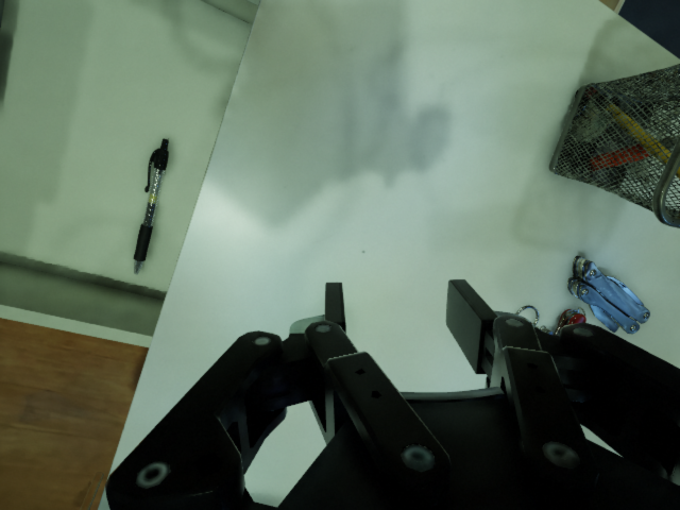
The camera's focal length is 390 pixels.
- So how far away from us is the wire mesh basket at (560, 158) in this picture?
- Approximately 315 mm.
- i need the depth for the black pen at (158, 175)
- Estimated at 379 mm.
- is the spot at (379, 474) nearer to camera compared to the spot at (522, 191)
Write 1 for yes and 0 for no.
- 1
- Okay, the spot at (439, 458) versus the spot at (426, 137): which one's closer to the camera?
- Closer: the spot at (439, 458)
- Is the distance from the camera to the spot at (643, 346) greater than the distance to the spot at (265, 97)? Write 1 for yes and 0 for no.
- 1
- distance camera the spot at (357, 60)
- That's 262 mm.
